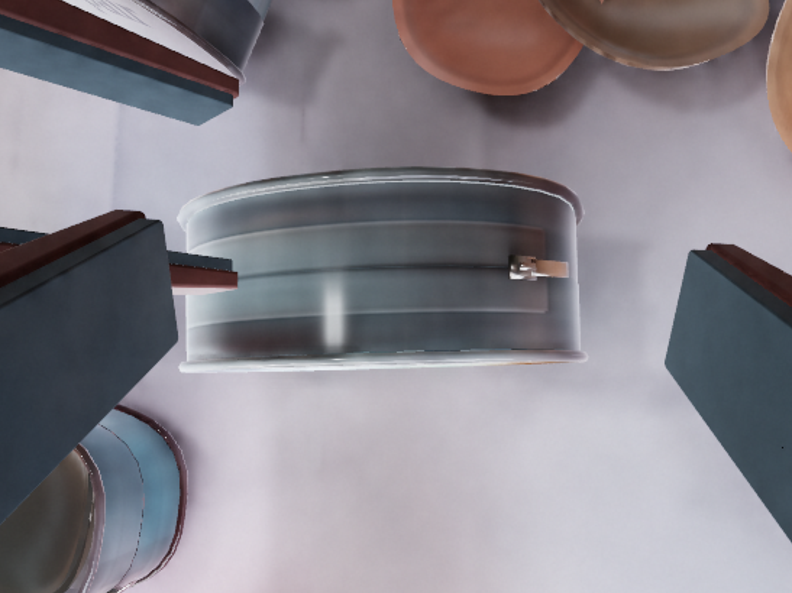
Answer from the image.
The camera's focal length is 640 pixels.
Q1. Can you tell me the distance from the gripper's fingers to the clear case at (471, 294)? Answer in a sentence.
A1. The clear case at (471, 294) is located 94 millimetres from the end effector's fingertips.

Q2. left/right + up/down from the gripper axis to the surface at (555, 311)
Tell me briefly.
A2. Move 40 millimetres to the right and 45 millimetres down.

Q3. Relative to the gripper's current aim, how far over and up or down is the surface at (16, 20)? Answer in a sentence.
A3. The horizontal and vertical correction to target the surface at (16, 20) is 83 millimetres to the left and 40 millimetres up.

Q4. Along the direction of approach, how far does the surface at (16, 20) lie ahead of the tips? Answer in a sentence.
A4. Depth-wise, along the approach, the surface at (16, 20) lies in front of the fingers by 40 millimetres.

